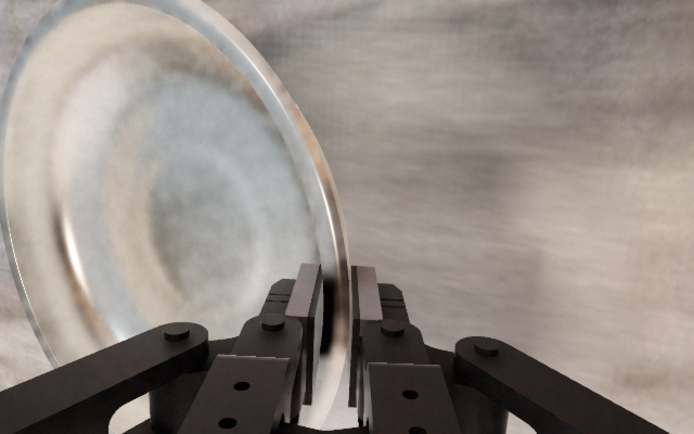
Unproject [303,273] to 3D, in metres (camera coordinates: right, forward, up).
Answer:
(-0.011, 0.147, -0.015)

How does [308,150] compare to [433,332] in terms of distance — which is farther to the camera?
[433,332]

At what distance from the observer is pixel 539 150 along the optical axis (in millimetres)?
215

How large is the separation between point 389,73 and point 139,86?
9.9 centimetres

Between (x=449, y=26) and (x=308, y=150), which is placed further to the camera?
(x=449, y=26)

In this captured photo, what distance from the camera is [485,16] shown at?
0.699 ft

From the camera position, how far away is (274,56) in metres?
0.256

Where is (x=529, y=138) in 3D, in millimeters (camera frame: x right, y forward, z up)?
(70, 216, 30)

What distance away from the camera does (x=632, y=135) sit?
0.658 feet

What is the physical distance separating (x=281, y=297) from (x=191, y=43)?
9.5cm

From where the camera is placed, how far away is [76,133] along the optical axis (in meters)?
0.227

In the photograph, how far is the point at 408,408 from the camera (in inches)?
3.21

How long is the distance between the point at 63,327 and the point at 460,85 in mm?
190

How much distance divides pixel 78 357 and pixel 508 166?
0.625ft

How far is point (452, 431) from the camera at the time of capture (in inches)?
3.02

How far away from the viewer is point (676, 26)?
0.617 feet

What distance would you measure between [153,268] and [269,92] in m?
0.117

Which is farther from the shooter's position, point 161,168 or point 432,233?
point 432,233

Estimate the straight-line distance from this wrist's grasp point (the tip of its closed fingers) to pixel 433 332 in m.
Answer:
0.110

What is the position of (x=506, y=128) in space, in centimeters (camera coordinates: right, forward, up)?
(6.2, 21.9, 3.4)

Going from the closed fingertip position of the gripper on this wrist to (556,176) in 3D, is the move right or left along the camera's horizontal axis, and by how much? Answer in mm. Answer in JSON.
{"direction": "right", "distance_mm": 83}

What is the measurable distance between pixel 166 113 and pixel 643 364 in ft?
0.667

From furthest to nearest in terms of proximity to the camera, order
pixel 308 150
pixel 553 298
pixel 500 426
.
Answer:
pixel 553 298
pixel 308 150
pixel 500 426

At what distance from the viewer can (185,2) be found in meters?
0.149

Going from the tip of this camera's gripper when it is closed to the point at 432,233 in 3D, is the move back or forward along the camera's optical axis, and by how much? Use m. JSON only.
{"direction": "forward", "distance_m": 0.088}

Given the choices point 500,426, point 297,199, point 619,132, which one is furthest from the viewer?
point 619,132

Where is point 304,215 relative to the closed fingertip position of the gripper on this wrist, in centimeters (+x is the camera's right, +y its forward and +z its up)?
(-1.1, 2.5, 2.5)
